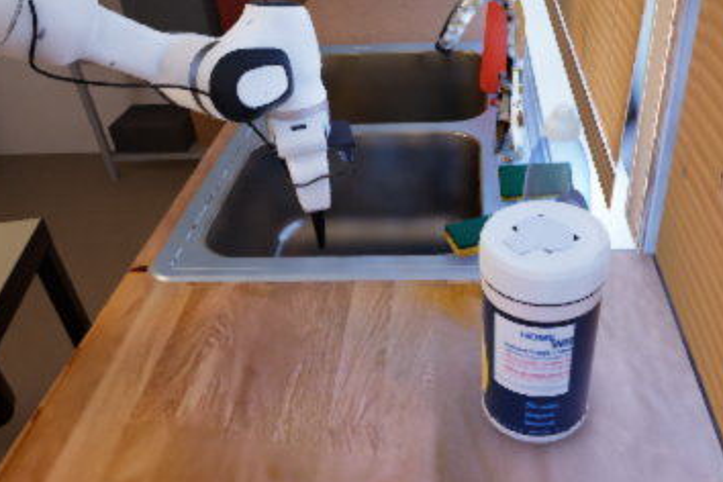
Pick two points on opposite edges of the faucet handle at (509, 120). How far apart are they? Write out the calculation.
Physical span ≈ 10.7 cm
Endpoints: (509, 94), (509, 163)
Span in pixels = 163 − 94 = 69 px
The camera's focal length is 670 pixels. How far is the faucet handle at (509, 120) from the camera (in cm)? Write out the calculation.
Distance from the camera = focal length × physical span ÷ span in pixels = 670 × 10.7 ÷ 69 = 103.9 cm
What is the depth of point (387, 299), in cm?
81.0
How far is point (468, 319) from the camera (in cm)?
77.4
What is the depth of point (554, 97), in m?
1.249
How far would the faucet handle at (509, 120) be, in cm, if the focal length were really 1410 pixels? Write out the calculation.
Distance from the camera = focal length × physical span ÷ span in pixels = 1410 × 10.7 ÷ 69 = 218.7 cm
